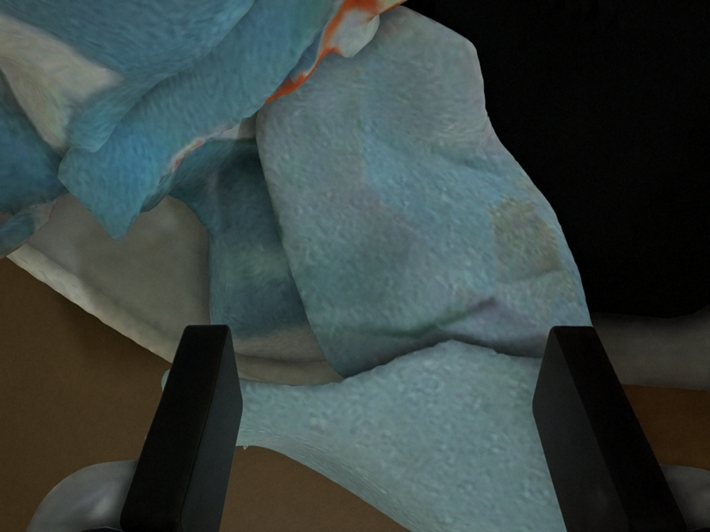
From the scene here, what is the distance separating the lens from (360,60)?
0.508ft

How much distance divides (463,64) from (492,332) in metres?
0.07

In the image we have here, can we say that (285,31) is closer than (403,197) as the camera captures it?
Yes

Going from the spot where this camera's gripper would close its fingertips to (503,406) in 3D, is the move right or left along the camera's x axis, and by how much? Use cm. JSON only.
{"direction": "right", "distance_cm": 3.3}

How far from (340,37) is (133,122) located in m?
0.05

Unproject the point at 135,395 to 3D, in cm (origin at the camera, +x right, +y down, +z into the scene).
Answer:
(-10.1, 6.0, 27.6)

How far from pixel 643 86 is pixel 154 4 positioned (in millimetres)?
114

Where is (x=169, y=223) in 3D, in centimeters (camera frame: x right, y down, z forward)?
(-7.6, -1.8, 24.5)

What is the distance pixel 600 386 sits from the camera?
88 mm

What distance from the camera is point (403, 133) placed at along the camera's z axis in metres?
0.17

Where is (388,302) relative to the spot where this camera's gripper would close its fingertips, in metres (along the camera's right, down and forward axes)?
(0.004, -0.005, 0.057)

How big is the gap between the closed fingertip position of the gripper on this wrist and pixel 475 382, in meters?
0.05

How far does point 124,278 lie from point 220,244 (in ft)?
0.14

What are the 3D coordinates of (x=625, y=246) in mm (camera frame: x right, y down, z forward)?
(81, -6, 178)

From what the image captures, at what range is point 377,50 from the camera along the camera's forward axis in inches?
5.95

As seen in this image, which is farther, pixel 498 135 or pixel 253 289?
pixel 253 289

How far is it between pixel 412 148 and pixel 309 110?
32 millimetres

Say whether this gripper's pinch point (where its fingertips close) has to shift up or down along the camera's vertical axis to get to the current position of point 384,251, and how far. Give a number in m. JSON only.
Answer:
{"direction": "up", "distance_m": 0.019}

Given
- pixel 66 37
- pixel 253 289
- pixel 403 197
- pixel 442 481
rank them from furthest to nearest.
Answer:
pixel 253 289
pixel 403 197
pixel 442 481
pixel 66 37

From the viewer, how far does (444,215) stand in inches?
6.78

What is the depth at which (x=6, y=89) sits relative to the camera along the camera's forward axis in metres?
0.16

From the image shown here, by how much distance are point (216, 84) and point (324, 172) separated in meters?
0.06

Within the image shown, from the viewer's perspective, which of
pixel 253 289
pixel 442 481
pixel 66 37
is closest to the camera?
pixel 66 37

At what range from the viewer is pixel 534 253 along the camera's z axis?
17.3 centimetres

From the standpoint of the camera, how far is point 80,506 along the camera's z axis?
0.246 feet

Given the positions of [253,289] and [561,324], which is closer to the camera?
[561,324]

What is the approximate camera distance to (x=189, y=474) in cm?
7.6
